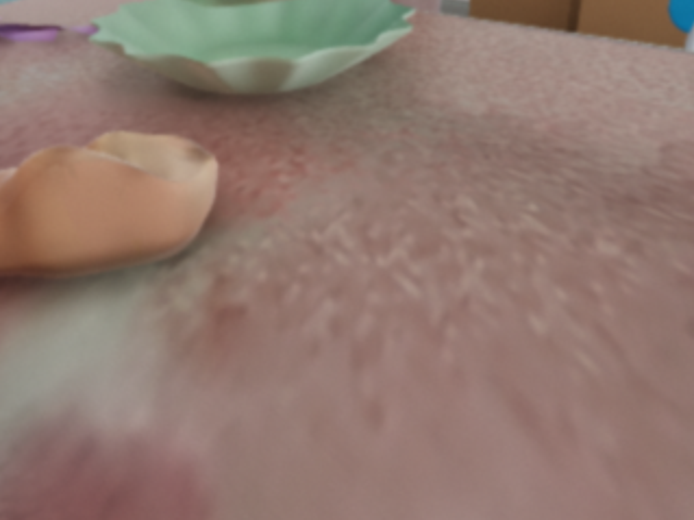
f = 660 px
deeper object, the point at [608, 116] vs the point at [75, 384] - the point at [608, 116]
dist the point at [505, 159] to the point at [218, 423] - 17.7 centimeters
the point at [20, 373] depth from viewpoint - 17.9 centimeters
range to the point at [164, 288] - 21.0 centimeters
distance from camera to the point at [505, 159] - 28.5 centimeters
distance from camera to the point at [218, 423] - 16.5 centimeters
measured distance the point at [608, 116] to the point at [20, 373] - 28.2 centimeters
